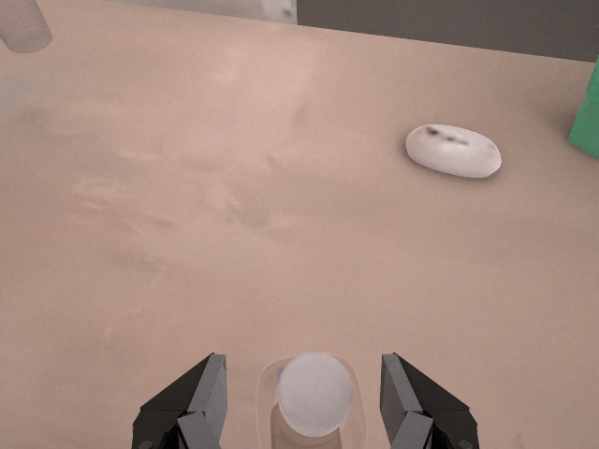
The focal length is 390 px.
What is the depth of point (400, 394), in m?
0.139
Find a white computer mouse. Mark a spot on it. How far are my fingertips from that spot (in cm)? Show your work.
Where the fingertips would meet: pixel (303, 373), depth ~ 17.5 cm
White computer mouse: pixel (430, 153), depth ~ 49.4 cm
Forward = object depth - fingertip depth = 49.4 - 17.5 = 31.9 cm
Right of the fingertips ~ 16.4 cm
Down from the fingertips ~ -15.6 cm
Total distance = sqrt(forward**2 + right**2 + down**2) = sqrt(31.9**2 + 16.4**2 + (-15.6)**2) = 39.1 cm
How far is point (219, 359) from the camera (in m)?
0.161
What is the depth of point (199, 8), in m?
0.864
